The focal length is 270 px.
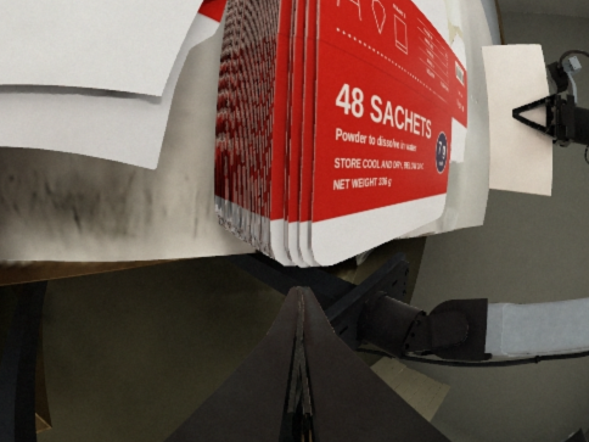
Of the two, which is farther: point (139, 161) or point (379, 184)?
point (379, 184)

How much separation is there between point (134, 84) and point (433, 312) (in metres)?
0.292

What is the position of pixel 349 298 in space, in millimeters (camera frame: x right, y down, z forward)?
(62, 87, 292)

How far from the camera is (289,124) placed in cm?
11.6

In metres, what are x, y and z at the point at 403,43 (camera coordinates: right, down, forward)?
(0.079, -0.130, 0.158)

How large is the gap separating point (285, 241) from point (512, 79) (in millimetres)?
444

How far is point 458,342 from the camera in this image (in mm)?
205

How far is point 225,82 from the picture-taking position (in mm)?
142

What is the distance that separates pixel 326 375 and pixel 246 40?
0.151 metres

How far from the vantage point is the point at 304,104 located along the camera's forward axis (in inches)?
4.45

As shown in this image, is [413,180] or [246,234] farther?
[413,180]

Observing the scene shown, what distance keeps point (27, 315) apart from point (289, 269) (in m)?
0.479

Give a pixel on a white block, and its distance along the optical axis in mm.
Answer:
(506,82), 295 mm

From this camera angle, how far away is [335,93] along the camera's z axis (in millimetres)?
121

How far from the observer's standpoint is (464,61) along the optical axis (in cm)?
27.9

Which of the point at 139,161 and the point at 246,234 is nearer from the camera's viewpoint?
the point at 139,161

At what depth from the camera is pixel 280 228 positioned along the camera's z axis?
12.9cm

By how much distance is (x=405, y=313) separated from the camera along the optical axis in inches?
10.49
